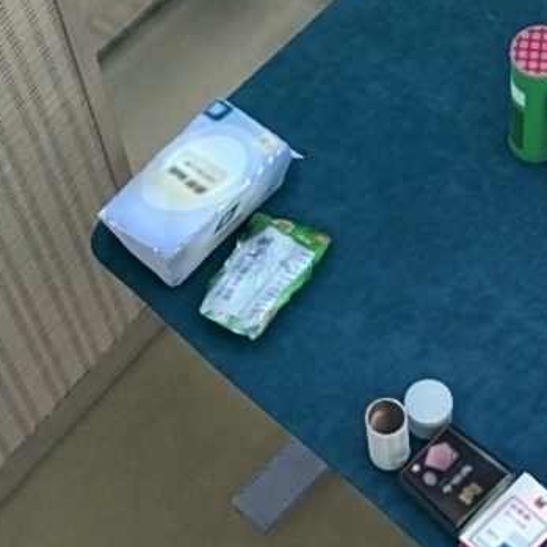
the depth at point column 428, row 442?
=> 2.34 m or so.
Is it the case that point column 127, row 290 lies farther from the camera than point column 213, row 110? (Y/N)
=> Y
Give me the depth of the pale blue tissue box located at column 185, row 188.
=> I'd estimate 2.38 m.
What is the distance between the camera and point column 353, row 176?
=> About 2.50 m from the camera.
